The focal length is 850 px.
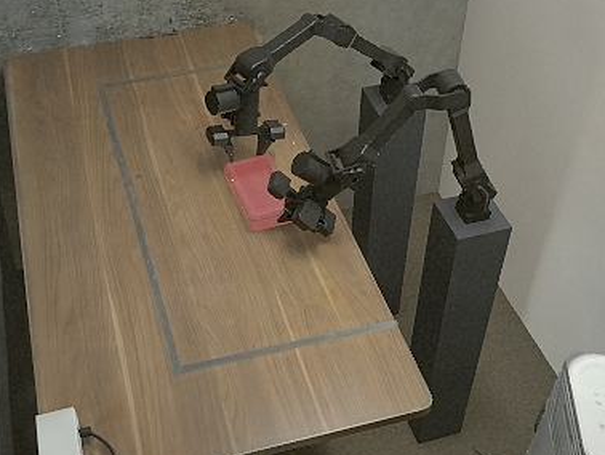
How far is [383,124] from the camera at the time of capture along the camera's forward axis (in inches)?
69.26

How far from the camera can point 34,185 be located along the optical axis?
208.5 centimetres

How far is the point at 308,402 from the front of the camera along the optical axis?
5.350ft

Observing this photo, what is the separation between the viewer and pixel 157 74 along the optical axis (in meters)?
2.439

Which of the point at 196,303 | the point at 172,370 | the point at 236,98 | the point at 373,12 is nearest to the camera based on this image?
the point at 172,370

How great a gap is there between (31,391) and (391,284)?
1216mm

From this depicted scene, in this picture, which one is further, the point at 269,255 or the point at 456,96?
the point at 269,255

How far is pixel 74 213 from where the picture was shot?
2.011 meters

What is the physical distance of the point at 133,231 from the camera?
1970 mm

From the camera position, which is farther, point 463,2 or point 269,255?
point 463,2

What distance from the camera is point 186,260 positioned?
1.904m

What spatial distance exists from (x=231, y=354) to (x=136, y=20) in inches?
49.65

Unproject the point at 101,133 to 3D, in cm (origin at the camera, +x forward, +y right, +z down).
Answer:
(223.6, -52.8, -24.6)

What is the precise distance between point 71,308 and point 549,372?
164.7cm

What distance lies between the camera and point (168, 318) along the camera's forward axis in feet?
5.845

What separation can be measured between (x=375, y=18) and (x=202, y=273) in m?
1.279

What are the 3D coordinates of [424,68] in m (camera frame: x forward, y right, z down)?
(2.972, 0.426, -0.554)

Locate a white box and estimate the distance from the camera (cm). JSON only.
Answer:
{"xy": [66, 447], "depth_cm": 150.1}
